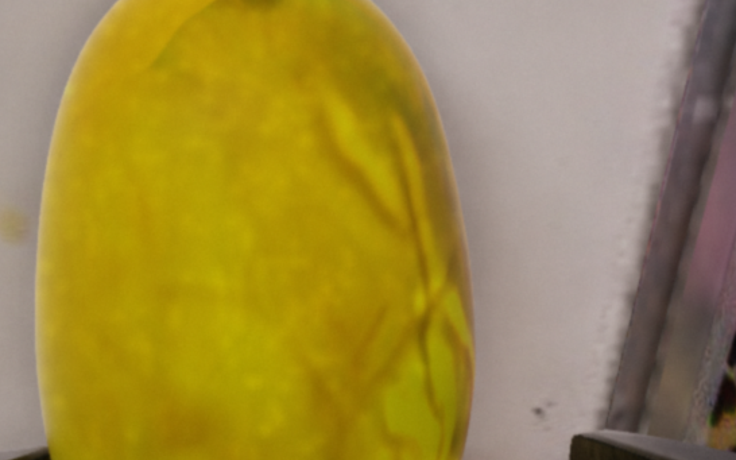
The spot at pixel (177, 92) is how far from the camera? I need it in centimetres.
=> Somewhere near 8.8 centimetres.
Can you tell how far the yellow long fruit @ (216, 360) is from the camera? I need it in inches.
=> Around 3.6 inches.
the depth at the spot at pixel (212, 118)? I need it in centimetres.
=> The spot at pixel (212, 118) sits about 8.8 centimetres away.
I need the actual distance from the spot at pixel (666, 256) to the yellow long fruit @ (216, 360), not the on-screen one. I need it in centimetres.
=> 16.1 centimetres or so.
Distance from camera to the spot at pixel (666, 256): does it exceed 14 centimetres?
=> Yep
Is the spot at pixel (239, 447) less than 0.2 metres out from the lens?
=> Yep
